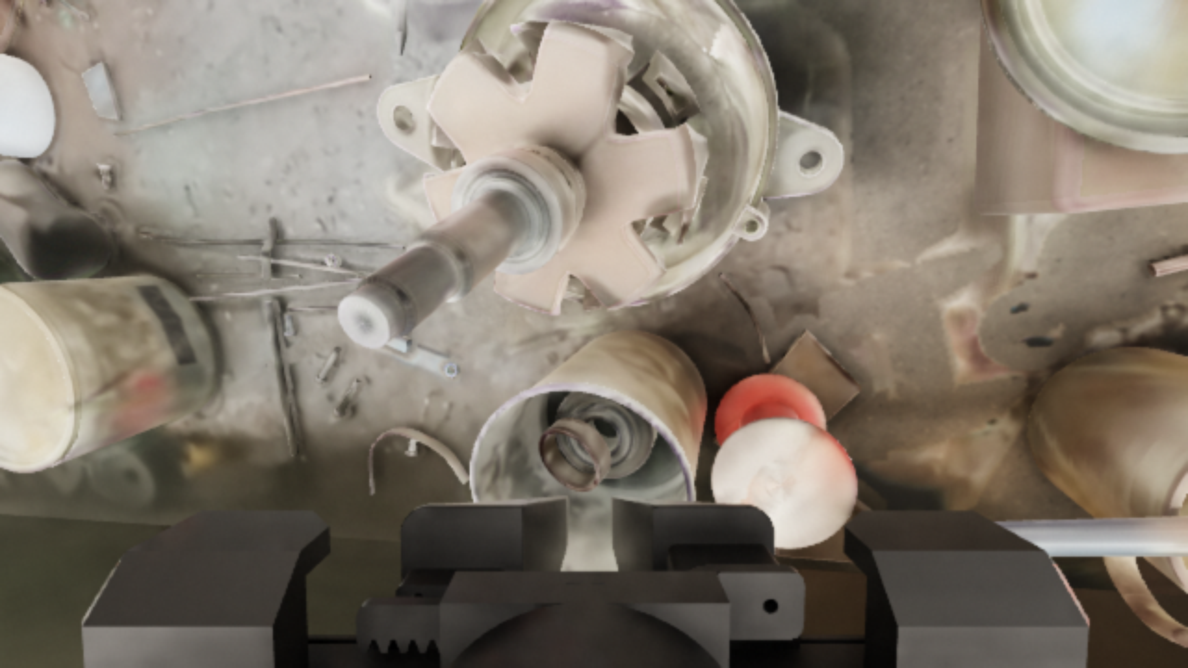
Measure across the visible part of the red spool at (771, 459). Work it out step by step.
Real size ~ 8.4 cm
Opposite edges: (731, 385), (817, 543)
Size in pixels = sqrt((817 - 731)**2 + (543 - 385)**2) = 180 px
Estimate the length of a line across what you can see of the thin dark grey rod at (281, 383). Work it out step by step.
Real size ~ 11.0 cm
Opposite edges: (267, 300), (295, 456)
Size in pixels = sqrt((295 - 267)**2 + (456 - 300)**2) = 158 px
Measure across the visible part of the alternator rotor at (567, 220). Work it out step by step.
Real size ~ 8.4 cm
Opposite edges: (451, 170), (664, 263)
Size in pixels = sqrt((664 - 451)**2 + (263 - 170)**2) = 232 px
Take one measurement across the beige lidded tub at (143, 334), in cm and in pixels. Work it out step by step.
Real size ~ 10.1 cm
Opposite edges: (101, 278), (142, 432)
Size in pixels = sqrt((142 - 101)**2 + (432 - 278)**2) = 159 px
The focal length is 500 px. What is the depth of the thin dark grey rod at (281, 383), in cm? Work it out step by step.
Distance = focal length * real size / size in pixels = 500 * 11.0 / 158 = 34.8 cm
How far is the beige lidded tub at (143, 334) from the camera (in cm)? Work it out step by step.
Distance = focal length * real size / size in pixels = 500 * 10.1 / 159 = 31.8 cm
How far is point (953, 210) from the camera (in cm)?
22.8
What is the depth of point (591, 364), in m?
0.212
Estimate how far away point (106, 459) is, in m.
0.416
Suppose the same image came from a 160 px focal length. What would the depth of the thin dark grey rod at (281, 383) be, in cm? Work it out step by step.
Distance = focal length * real size / size in pixels = 160 * 11.0 / 158 = 11.1 cm
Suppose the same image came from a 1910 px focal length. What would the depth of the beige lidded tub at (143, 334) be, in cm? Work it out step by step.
Distance = focal length * real size / size in pixels = 1910 * 10.1 / 159 = 121.3 cm
